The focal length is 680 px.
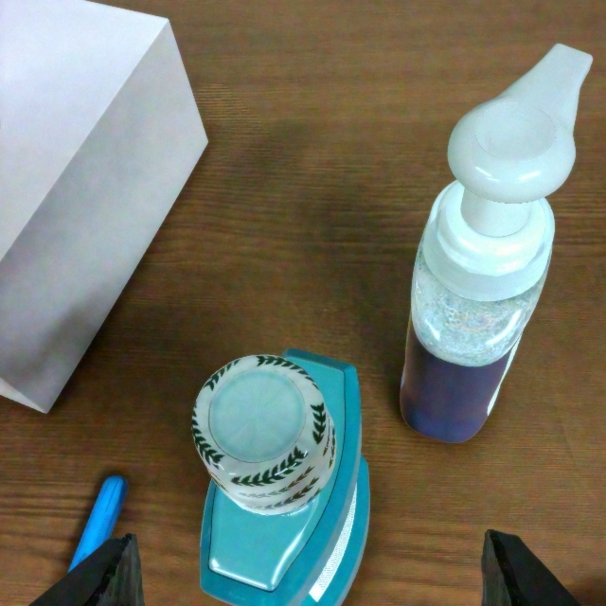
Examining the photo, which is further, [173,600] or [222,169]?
[222,169]

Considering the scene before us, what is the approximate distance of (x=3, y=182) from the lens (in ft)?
0.990

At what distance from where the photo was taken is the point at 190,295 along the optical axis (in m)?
0.374

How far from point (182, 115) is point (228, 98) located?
0.220ft

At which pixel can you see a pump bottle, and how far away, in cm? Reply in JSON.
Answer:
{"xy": [444, 326], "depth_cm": 24.1}

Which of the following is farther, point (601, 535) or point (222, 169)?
point (222, 169)

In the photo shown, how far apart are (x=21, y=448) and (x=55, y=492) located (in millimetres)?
31

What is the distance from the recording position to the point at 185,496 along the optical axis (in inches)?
12.69

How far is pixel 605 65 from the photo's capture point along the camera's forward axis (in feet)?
1.392

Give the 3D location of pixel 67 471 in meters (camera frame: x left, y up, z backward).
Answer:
(0.115, -0.082, -0.334)

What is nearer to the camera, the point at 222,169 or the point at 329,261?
the point at 329,261

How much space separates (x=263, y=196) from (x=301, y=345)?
0.326 ft

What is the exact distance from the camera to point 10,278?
0.954 feet

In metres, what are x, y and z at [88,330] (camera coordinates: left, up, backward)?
(0.112, -0.015, -0.359)

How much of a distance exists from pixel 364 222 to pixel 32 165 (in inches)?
6.92

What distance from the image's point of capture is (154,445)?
336 millimetres

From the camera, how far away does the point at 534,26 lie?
0.446 m

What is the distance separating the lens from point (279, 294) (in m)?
0.369
